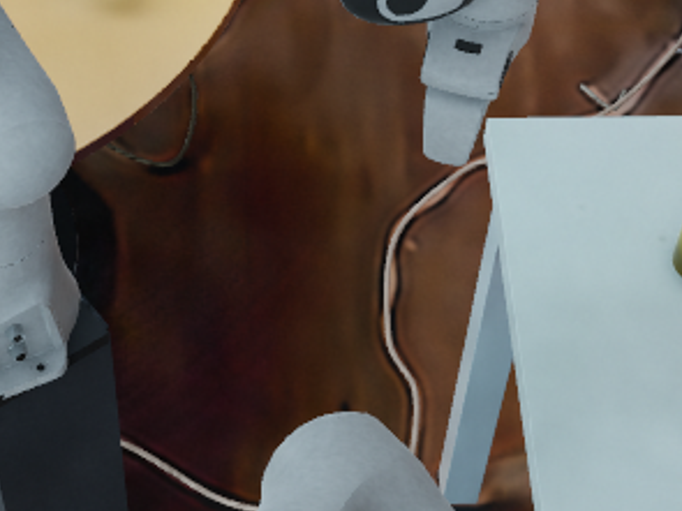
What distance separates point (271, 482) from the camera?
3.715 ft

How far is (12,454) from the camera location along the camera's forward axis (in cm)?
169.4

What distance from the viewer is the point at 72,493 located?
1.83 metres

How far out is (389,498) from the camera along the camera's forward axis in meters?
1.10

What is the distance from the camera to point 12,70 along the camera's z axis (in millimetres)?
1306

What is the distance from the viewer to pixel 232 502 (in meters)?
2.39

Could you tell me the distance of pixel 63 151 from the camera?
4.310 ft
